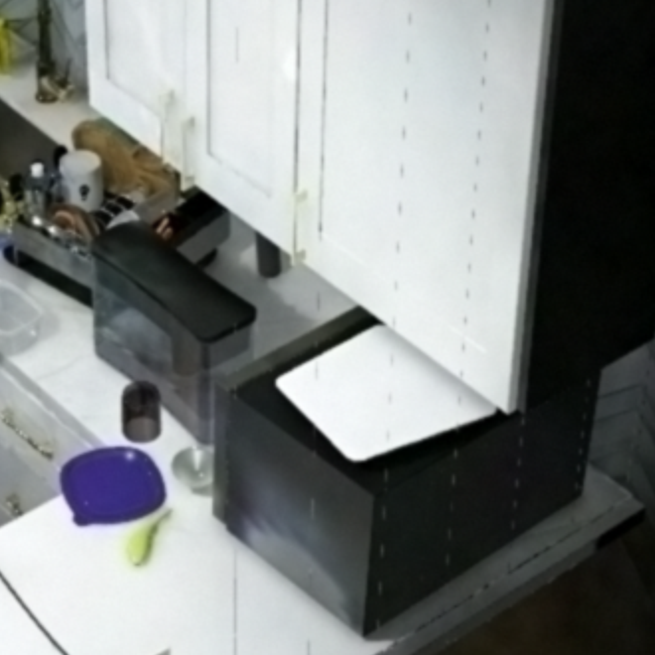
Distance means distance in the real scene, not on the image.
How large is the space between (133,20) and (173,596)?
1019 millimetres

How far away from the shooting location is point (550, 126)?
3.723 m

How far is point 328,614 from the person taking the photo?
423.9 centimetres

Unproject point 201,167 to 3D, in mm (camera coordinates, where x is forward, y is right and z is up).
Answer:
(4490, -223, 283)

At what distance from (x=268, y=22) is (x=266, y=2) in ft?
0.118

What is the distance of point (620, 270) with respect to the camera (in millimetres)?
4054

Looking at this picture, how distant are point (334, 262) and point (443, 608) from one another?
605 mm

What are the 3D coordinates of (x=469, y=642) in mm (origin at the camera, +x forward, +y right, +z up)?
(5135, 285, -631)

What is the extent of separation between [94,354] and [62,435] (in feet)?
0.543

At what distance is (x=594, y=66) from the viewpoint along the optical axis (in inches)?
146.28

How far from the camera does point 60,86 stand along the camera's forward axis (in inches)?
208.07

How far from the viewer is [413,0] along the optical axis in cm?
382.1

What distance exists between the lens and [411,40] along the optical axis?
152.22 inches

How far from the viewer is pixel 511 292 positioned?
392.9 cm

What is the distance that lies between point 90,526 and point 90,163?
867mm

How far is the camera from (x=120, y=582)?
4.282 meters

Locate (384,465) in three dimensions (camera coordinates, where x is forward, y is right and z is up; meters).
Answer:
(4.040, 0.089, -0.218)

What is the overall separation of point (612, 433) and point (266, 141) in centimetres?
79.3
